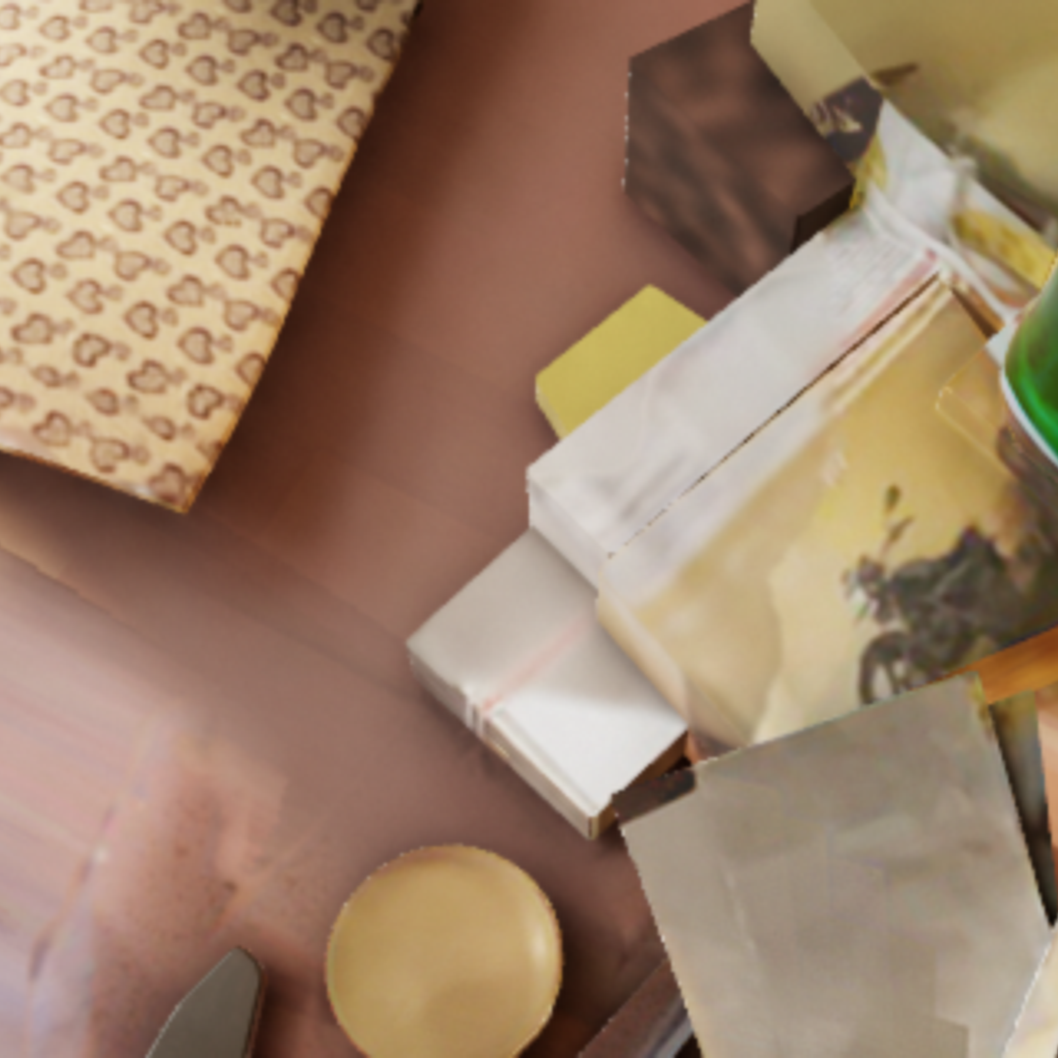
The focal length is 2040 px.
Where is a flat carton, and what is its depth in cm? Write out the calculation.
Pixel: (567, 504)
Endpoints: (549, 539), (887, 234)
Size in pixels = sqrt((887 - 549)^2 + (539 - 234)^2) = 455 px
Physical size ≈ 17.1 cm
Depth = focal length * physical size / size in pixels = 2040 * 17.1 / 455 = 76.7 cm
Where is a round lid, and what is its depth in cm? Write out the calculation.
Pixel: (467, 943)
Endpoints: (328, 952), (561, 952)
Size in pixels = 561 - 328 = 233 px
Physical size ≈ 8.0 cm
Depth = focal length * physical size / size in pixels = 2040 * 8.0 / 233 = 70.0 cm
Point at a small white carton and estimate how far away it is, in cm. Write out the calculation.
Pixel: (610, 738)
Endpoints: (493, 748), (608, 633)
Size in pixels = sqrt((608 - 493)^2 + (748 - 633)^2) = 163 px
Physical size ≈ 5.9 cm
Depth = focal length * physical size / size in pixels = 2040 * 5.9 / 163 = 73.8 cm
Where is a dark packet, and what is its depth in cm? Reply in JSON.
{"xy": [732, 216], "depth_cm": 79.2}
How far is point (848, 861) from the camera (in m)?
0.63
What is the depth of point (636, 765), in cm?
72.6
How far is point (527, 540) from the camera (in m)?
0.75
